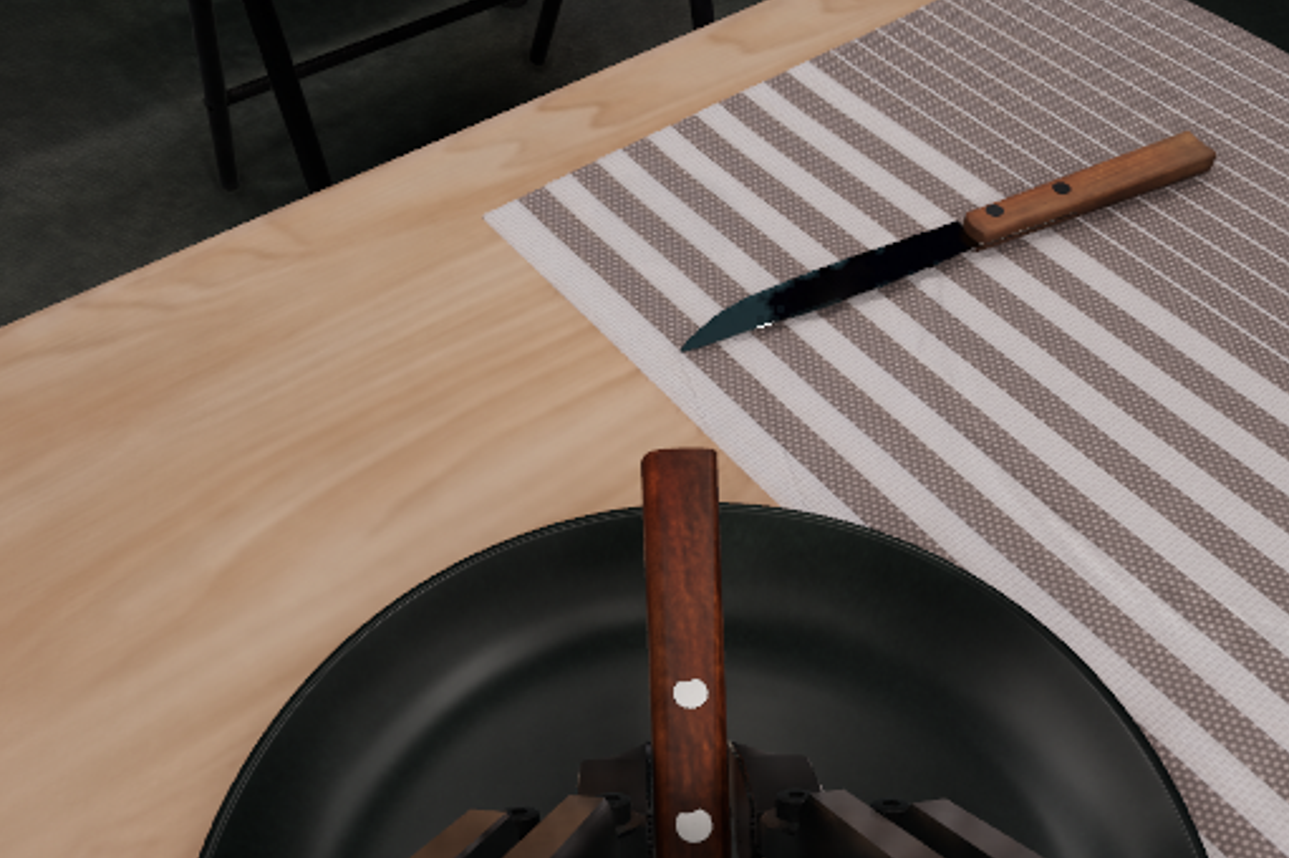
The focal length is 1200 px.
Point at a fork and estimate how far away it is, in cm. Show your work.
Position in the image: (692, 485)
Edges: (648, 666), (723, 664)
Size in pixels = √((723 - 648)² + (666 - 664)²) = 75 px
True size ≈ 1.5 cm
Distance = focal length × true size / size in pixels = 1200 × 1.5 / 75 = 24.0 cm
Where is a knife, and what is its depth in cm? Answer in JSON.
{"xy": [1022, 213], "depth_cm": 39.7}
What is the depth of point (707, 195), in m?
0.419
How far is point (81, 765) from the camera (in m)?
0.292
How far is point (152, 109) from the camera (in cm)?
145.4
